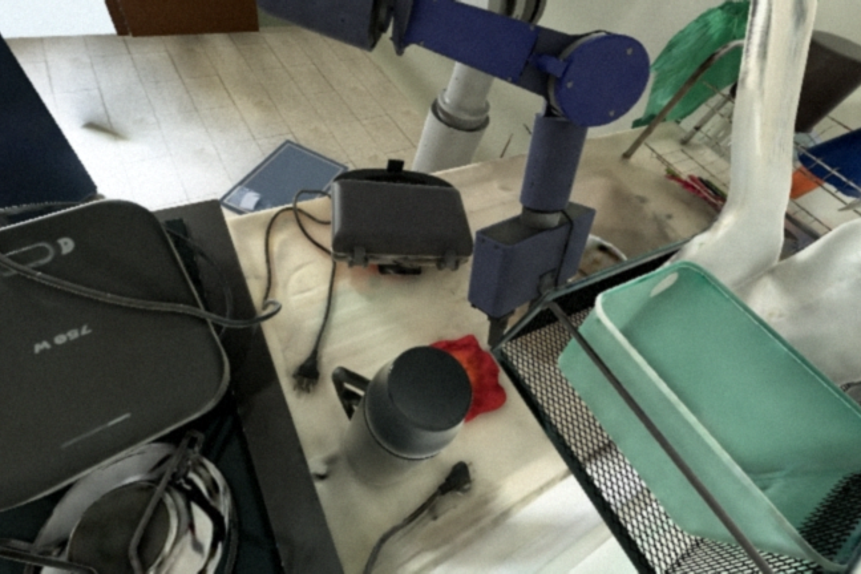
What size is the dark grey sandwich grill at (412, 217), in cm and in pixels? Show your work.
Real size ≈ 21.6 cm
Opposite edges: (331, 219), (466, 216)
Size in the image = √((466 − 331)² + (219 − 216)²) = 135 px
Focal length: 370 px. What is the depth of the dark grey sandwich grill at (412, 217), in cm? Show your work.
Depth = focal length × real size ÷ size in the image = 370 × 21.6 ÷ 135 = 59.2 cm
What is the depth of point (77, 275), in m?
0.309
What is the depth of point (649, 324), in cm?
24.3
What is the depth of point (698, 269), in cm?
21.6
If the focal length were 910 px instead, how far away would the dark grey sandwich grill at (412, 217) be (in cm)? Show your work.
Depth = focal length × real size ÷ size in the image = 910 × 21.6 ÷ 135 = 145.6 cm
